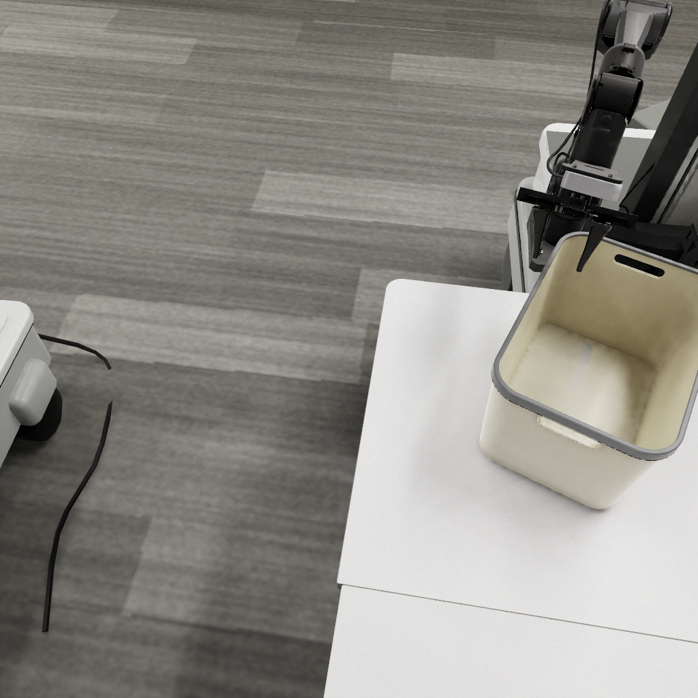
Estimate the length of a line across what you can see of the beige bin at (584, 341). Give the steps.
True size ~ 39.8 cm
Edge pixels: (556, 491), (641, 249)
Apparent size = sqrt((641 - 556)**2 + (491 - 249)**2) = 256 px
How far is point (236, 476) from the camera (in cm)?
180.3
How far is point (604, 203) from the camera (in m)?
1.605
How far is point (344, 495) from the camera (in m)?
1.771
